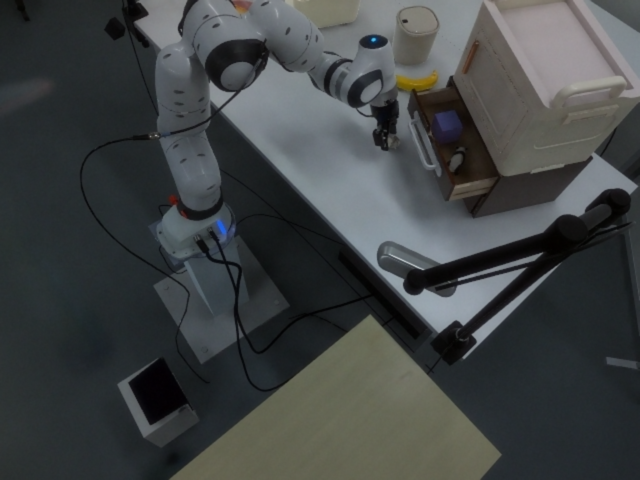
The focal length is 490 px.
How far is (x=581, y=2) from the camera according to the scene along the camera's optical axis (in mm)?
1153

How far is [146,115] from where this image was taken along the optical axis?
2.453m

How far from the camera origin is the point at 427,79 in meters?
1.577

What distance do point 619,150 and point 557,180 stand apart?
1173 mm

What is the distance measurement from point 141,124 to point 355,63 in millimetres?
1581

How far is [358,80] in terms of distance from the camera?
117.9 centimetres

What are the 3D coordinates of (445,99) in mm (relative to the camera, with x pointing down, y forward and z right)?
(-405, 1406, 362)

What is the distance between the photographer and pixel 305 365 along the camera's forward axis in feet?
6.363

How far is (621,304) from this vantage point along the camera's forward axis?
212.0cm

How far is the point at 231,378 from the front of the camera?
6.245ft

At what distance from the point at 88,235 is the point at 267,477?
1.470 metres

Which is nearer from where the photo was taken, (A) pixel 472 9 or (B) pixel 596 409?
(A) pixel 472 9

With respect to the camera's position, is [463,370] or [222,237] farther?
[463,370]

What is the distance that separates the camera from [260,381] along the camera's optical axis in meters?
1.904

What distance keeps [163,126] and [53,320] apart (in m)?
1.297

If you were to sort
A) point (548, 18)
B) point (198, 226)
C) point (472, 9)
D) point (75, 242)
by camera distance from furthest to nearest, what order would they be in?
point (75, 242)
point (472, 9)
point (198, 226)
point (548, 18)

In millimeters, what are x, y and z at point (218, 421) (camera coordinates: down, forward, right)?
(681, 1832, -381)
